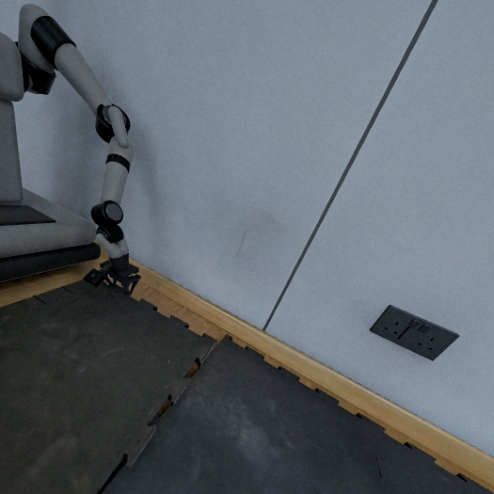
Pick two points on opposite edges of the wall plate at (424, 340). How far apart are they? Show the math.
Actual span ≈ 9.0 cm
Edge pixels: (407, 349), (421, 318)
Span in the image = √((421 - 407)² + (349 - 318)²) = 34 px
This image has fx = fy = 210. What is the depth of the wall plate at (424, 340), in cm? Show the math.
Distance = focal length × actual span / span in the image = 210 × 9.0 / 34 = 55.6 cm
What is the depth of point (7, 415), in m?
0.330
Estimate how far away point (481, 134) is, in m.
0.391
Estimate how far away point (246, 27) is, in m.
0.498
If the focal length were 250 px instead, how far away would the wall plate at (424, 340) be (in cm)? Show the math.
Distance = focal length × actual span / span in the image = 250 × 9.0 / 34 = 66.2 cm
